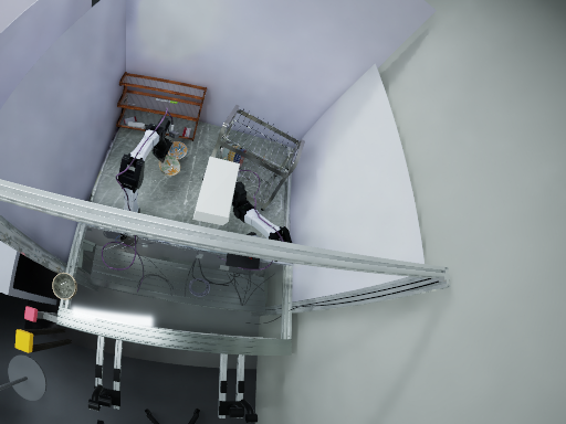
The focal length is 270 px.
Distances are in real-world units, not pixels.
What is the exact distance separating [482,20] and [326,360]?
1592mm

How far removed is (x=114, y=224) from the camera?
0.365 meters

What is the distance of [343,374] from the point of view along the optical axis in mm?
1011

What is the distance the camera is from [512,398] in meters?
0.381

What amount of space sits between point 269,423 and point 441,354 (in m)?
1.470

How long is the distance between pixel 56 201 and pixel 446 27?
136.1 cm

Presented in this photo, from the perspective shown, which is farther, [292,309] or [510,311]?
[292,309]

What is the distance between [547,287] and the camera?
40.0cm

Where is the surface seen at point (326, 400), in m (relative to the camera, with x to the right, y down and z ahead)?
(0.206, 0.890, 1.053)

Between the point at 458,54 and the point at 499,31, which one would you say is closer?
the point at 499,31

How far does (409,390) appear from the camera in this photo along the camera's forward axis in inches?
27.14

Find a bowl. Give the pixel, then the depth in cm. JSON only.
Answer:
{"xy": [66, 285], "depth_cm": 93.5}

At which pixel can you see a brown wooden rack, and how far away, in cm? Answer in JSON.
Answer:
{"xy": [180, 114], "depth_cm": 141.0}

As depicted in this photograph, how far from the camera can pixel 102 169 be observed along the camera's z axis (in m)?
1.296

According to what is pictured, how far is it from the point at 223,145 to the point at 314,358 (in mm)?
1149

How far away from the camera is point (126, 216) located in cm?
38.0

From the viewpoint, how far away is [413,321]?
2.535 ft

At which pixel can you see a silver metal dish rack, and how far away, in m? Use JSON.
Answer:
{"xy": [258, 120], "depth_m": 1.359}

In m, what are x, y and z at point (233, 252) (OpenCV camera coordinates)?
(-0.084, 0.069, 0.454)

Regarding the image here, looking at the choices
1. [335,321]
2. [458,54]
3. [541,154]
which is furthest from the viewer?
[335,321]
